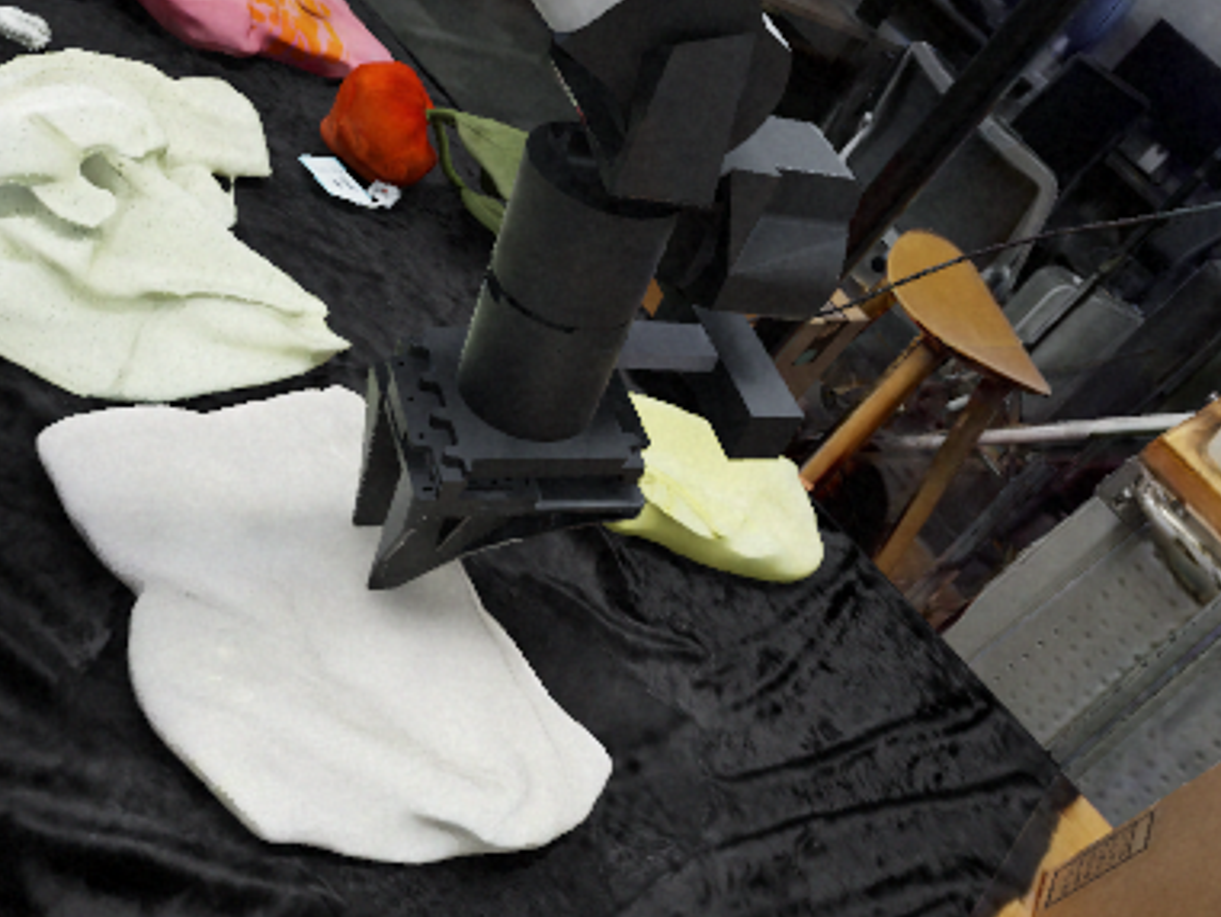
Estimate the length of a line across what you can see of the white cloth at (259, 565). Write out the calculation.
Real span ≈ 24.4 cm
Edges: (149, 407), (459, 855)
Span in the image = √((459 - 149)² + (855 - 407)²) = 545 px
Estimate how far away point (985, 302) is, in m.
1.845
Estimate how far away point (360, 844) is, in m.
0.408
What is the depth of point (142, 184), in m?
0.575
